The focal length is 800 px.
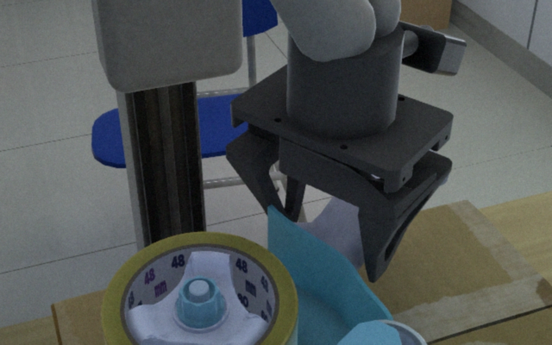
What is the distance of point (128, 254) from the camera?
2.134 metres

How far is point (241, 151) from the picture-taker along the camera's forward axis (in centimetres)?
43.6

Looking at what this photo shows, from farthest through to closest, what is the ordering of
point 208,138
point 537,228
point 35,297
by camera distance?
point 35,297 → point 208,138 → point 537,228

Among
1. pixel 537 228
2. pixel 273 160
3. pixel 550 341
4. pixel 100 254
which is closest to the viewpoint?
pixel 273 160

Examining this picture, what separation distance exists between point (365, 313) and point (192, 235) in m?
0.102

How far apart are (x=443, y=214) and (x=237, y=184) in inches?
46.36

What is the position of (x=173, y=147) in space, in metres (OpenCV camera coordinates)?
(-0.149, -0.037, 1.167)

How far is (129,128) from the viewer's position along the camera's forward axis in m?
1.127

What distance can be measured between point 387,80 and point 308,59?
0.132 feet

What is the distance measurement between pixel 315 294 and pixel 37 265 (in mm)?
1768

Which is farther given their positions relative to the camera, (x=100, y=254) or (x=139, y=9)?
(x=100, y=254)

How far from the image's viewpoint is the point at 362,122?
39.0 cm

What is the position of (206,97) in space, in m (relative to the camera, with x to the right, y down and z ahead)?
(-0.178, -0.194, 2.052)

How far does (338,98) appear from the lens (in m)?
0.381

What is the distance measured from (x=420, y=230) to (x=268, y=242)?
5.43 inches

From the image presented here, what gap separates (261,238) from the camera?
2187mm

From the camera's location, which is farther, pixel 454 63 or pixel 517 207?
pixel 517 207

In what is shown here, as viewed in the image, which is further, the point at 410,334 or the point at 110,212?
the point at 110,212

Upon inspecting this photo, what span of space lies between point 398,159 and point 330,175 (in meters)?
0.037

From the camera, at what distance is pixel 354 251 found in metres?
0.445

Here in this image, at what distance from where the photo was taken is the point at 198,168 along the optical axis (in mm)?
1185

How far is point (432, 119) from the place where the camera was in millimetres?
411

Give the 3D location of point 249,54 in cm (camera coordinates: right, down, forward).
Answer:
(-6.7, -29.8, 202.1)
